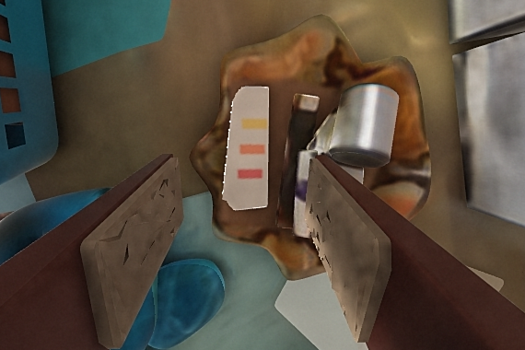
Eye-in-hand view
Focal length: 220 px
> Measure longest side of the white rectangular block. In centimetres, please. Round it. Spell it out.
Eight centimetres
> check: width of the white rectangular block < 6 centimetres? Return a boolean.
True
